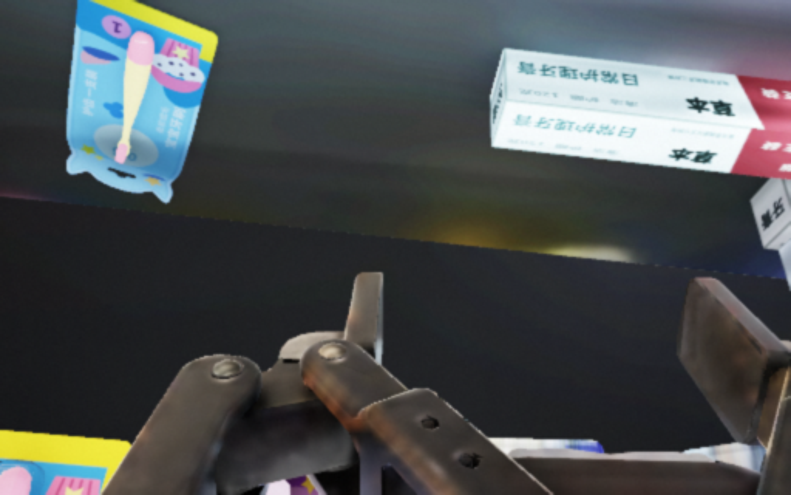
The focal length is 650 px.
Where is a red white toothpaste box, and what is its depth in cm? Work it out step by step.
Position in the image: (637, 102)
Edge pixels: (638, 162), (648, 65)
Size in pixels = sqrt((648 - 638)^2 + (162 - 65)^2) = 98 px
Real size ≈ 6.0 cm
Depth = focal length * real size / size in pixels = 650 * 6.0 / 98 = 39.8 cm
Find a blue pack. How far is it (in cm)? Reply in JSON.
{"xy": [147, 112], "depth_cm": 47.0}
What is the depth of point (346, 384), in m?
0.106
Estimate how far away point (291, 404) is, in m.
0.111
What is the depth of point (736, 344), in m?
0.133
